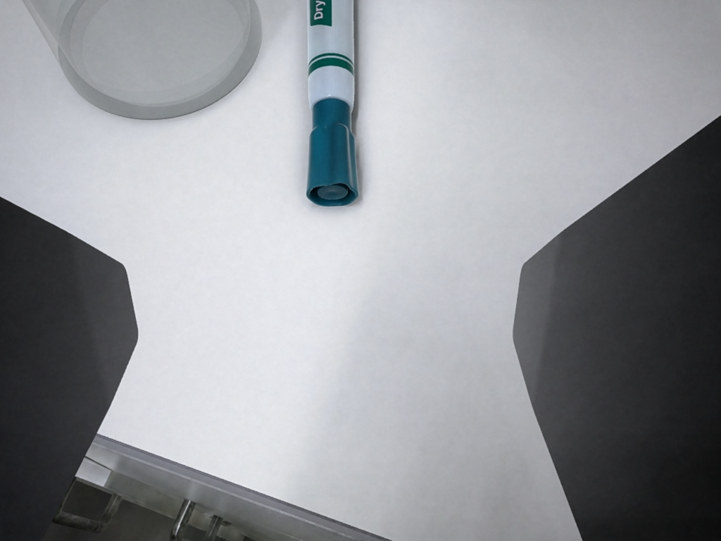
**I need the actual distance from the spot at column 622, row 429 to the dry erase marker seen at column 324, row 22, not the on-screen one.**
About 23.6 cm.

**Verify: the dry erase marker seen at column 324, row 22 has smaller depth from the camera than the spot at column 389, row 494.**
no

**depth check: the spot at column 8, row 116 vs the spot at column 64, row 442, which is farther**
I think the spot at column 8, row 116.

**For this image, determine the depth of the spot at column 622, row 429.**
Roughly 6.1 cm from the viewpoint.

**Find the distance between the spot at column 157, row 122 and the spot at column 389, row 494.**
Roughly 15.8 cm in a straight line.

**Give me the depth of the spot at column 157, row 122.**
Roughly 27.4 cm from the viewpoint.

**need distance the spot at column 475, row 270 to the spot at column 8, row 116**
About 18.1 cm.

